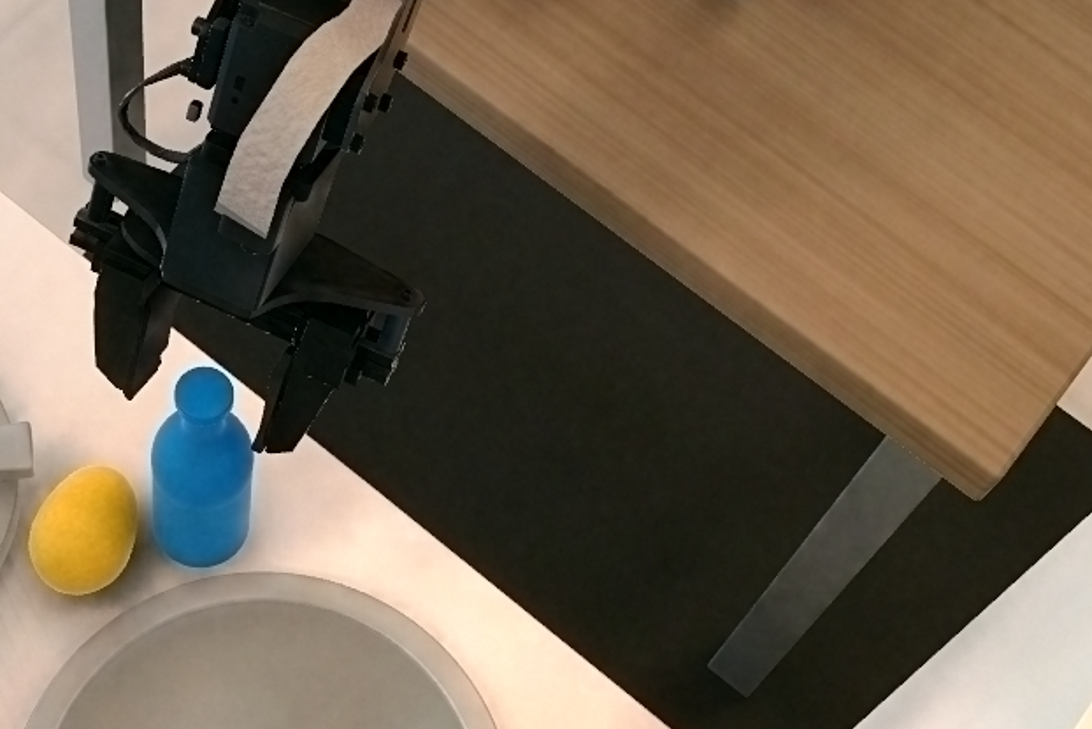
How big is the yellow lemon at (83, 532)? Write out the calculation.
Actual span ≈ 4.3 cm
Edges: (56, 589), (115, 470)
Span in pixels = √((115 - 56)² + (589 - 470)²) = 133 px
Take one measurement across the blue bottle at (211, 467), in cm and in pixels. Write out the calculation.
Actual span ≈ 3.1 cm
Edges: (150, 467), (252, 467)
Span in pixels = 252 - 150 = 102 px
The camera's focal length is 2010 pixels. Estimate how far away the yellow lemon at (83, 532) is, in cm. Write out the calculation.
Distance = focal length × actual span / span in pixels = 2010 × 4.3 / 133 = 65.0 cm
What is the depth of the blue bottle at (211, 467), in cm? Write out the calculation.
Distance = focal length × actual span / span in pixels = 2010 × 3.1 / 102 = 61.1 cm
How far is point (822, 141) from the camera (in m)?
0.661
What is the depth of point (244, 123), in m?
0.493
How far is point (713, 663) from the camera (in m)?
1.182
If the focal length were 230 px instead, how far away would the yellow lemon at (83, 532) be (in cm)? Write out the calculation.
Distance = focal length × actual span / span in pixels = 230 × 4.3 / 133 = 7.4 cm
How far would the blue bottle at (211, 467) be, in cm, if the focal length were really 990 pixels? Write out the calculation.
Distance = focal length × actual span / span in pixels = 990 × 3.1 / 102 = 30.1 cm
